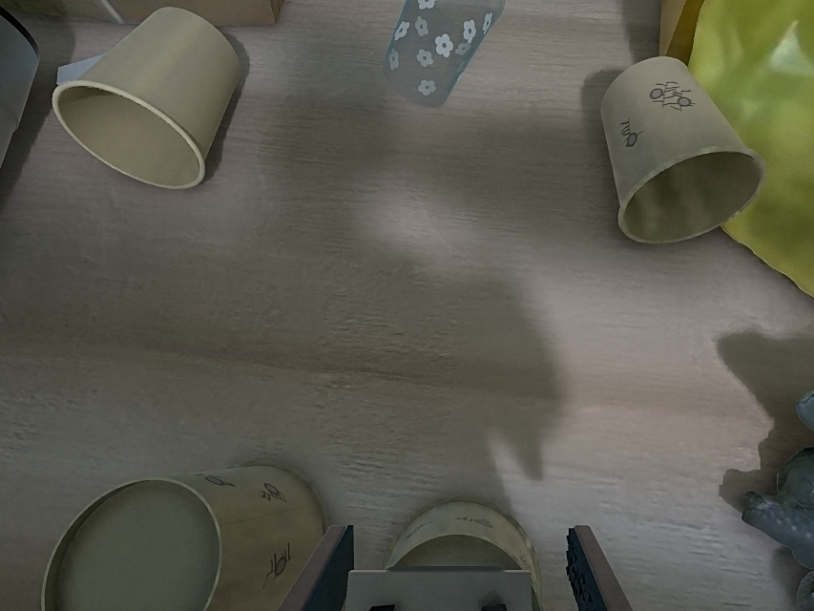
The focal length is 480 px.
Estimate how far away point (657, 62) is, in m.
0.26
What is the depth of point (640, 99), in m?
0.25
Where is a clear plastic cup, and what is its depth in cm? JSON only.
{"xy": [441, 61], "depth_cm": 28.1}
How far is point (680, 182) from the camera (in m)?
0.29
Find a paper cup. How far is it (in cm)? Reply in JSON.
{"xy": [701, 179], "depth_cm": 28.0}
